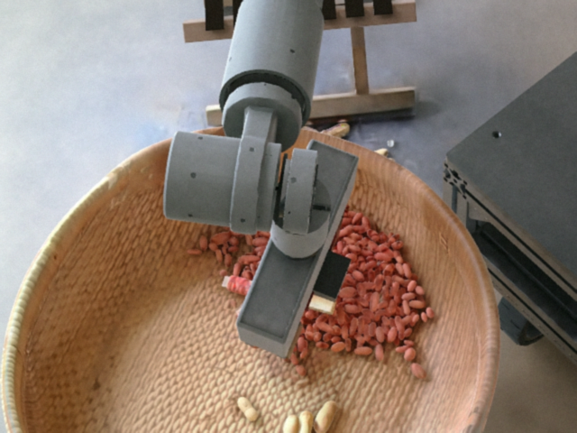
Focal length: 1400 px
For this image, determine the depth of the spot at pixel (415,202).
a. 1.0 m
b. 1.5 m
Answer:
b
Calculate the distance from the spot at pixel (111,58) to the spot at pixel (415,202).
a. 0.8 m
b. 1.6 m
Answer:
a
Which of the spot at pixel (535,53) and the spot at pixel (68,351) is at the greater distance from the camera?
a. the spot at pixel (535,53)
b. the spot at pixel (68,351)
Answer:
a
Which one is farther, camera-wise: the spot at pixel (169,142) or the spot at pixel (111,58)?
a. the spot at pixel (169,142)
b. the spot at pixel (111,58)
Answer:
b
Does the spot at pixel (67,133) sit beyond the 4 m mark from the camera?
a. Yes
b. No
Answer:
b
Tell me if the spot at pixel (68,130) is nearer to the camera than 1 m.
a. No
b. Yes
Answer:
a
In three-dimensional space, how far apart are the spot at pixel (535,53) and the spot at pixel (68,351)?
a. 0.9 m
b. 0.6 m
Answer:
a
